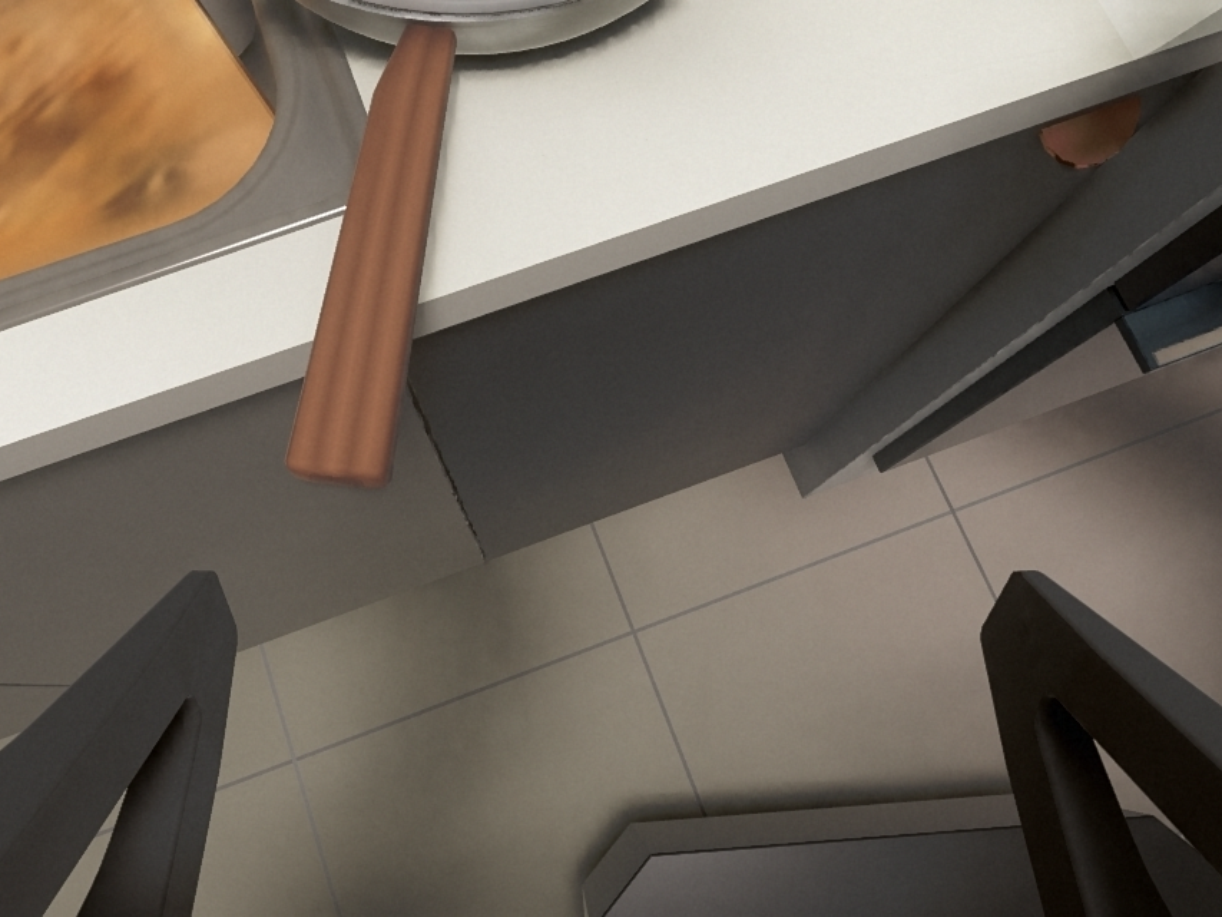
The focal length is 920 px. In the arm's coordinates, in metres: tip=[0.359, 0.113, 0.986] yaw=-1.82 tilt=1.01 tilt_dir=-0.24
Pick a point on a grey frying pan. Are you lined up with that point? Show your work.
Grey frying pan: at (357, 421)
Spot straight below the gripper: (550, 681)
Offset right in the picture ≈ -0.061 m
Offset up in the picture ≈ 0.062 m
Picture right, in the arm's axes = (cos(yaw), sin(yaw)) = (cos(-1.82), sin(-1.82)) = (-0.247, -0.969)
Picture up, in the arm's axes = (-sin(yaw), cos(yaw)) = (0.969, -0.247)
Move = offset right × picture right + offset up × picture up = -0.061 × (-0.247, -0.969) + 0.062 × (0.969, -0.247) = (0.075, 0.044) m
Target = tip + move = (0.359, 0.113) + (0.075, 0.044) = (0.434, 0.157) m
Length of the move = √(0.075² + 0.044²) = 0.087 m
Lined up (within 0.02 m)? 0.087 ≥ 0.02, so no
